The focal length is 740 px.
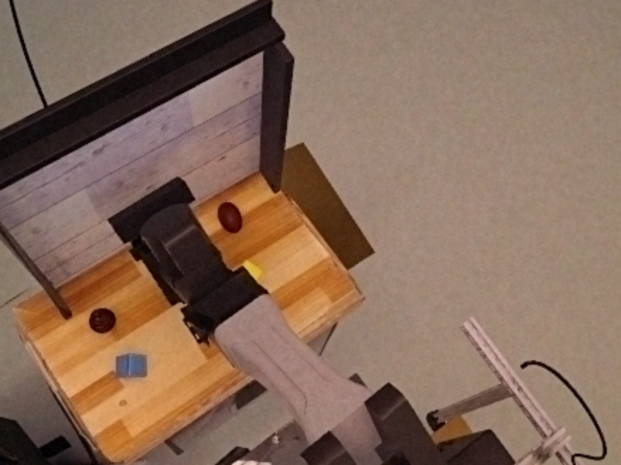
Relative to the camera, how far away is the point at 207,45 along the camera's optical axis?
726 millimetres

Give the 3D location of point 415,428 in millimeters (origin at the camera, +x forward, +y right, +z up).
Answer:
(566, 82, -153)

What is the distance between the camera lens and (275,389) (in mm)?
630

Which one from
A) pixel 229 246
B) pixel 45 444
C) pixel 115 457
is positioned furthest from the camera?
pixel 45 444

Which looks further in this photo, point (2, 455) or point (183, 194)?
point (2, 455)

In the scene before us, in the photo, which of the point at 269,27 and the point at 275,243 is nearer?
the point at 269,27

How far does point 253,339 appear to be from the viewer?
66.7 centimetres

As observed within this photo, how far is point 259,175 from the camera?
109.7 cm

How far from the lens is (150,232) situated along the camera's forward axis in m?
0.75

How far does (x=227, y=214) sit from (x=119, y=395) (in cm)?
28.4

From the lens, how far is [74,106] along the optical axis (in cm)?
68.0

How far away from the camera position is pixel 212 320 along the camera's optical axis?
712 millimetres

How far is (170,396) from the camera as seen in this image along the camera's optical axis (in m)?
0.98

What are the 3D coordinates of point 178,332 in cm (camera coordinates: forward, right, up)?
(101.1, -17.8, -13.7)

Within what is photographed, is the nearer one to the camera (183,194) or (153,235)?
(153,235)

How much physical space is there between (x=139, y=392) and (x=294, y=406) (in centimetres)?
44.1

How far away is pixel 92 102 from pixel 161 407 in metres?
0.45

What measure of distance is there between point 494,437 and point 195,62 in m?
0.69

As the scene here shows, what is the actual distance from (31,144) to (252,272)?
0.37m

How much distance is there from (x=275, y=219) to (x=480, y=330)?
33.9cm

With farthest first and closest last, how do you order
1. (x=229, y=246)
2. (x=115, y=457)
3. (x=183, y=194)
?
(x=229, y=246), (x=115, y=457), (x=183, y=194)

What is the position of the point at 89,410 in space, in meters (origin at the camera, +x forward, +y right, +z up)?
(0.968, -0.285, -0.231)

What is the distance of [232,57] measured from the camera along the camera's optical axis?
0.74m
